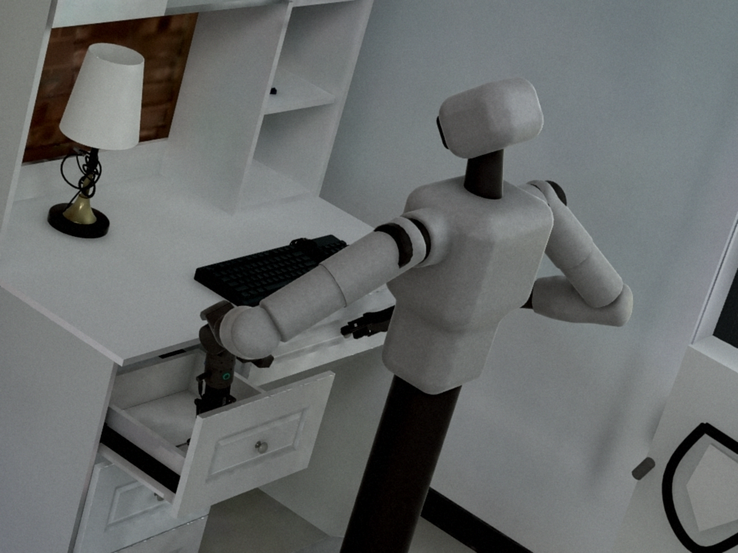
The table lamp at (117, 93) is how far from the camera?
4.03 m

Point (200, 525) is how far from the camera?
4.22 m

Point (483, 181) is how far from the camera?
3.68 m

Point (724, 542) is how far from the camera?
4.51 m

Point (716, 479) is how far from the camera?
4.52 m

